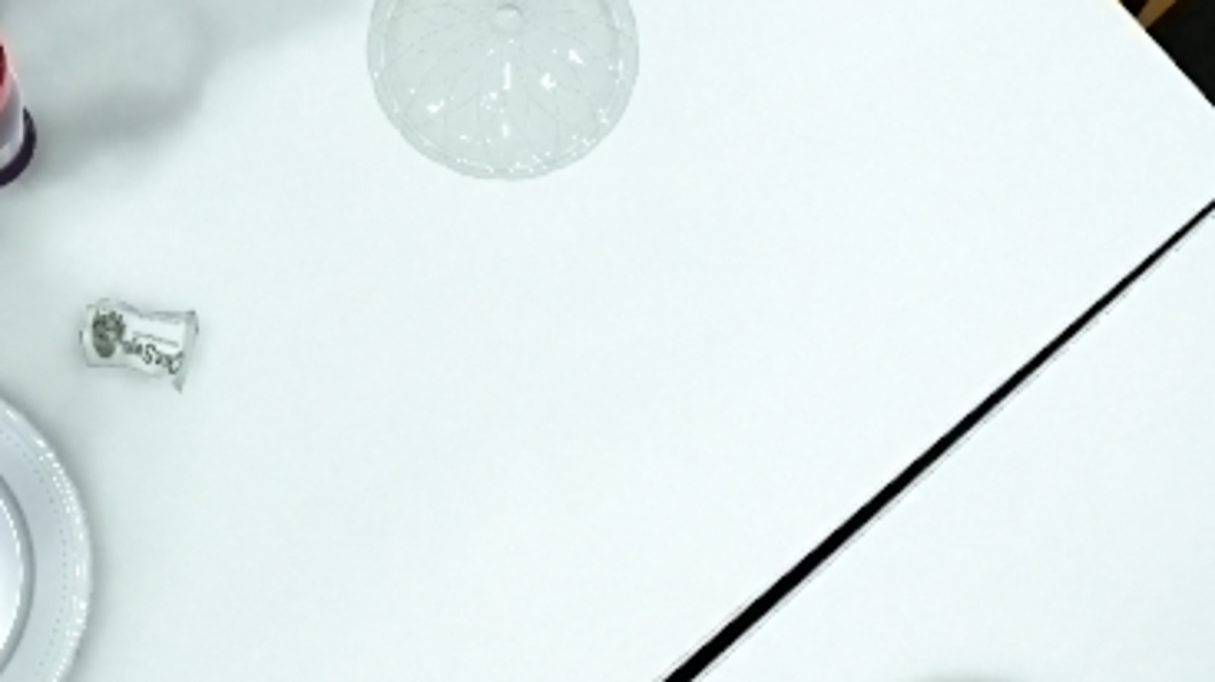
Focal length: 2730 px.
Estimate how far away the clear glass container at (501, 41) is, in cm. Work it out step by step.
Real span ≈ 12.5 cm
Edges: (368, 51), (638, 51)
Span in the image = 638 − 368 = 270 px
Depth = focal length × real span ÷ span in the image = 2730 × 12.5 ÷ 270 = 126.4 cm
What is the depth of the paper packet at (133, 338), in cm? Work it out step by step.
Real span ≈ 4.9 cm
Edges: (83, 326), (191, 353)
Span in the image = √((191 − 83)² + (353 − 326)²) = 111 px
Depth = focal length × real span ÷ span in the image = 2730 × 4.9 ÷ 111 = 120.5 cm
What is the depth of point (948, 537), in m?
1.241
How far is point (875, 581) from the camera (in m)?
1.233
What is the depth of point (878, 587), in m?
1.232
